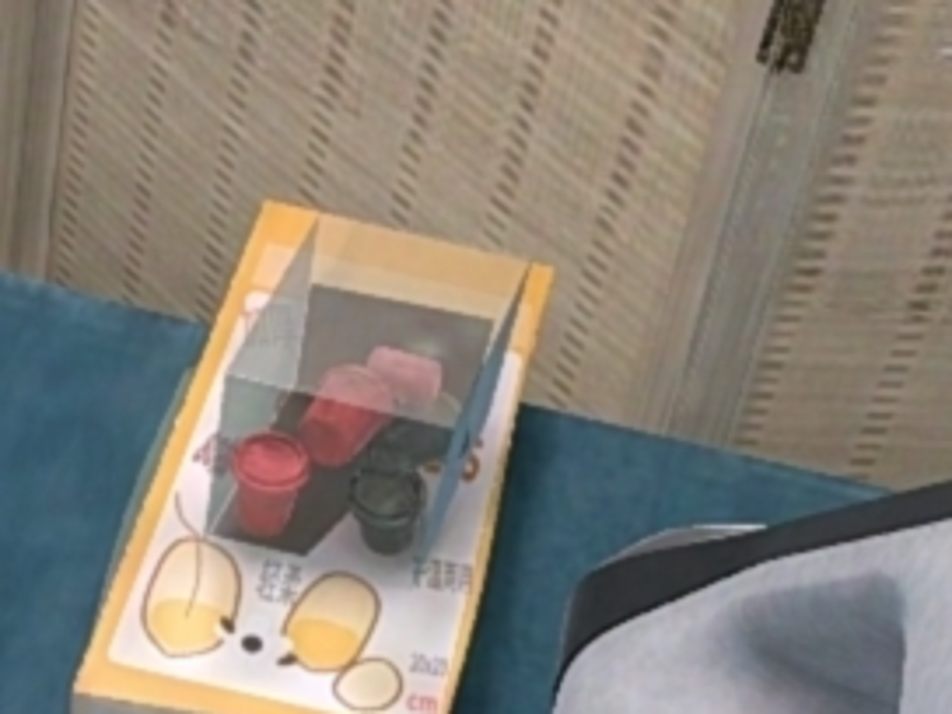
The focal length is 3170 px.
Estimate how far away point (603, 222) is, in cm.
157.2
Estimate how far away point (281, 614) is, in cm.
115.0
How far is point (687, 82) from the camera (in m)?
1.482
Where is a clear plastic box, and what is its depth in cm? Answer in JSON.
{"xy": [341, 421], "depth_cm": 111.0}
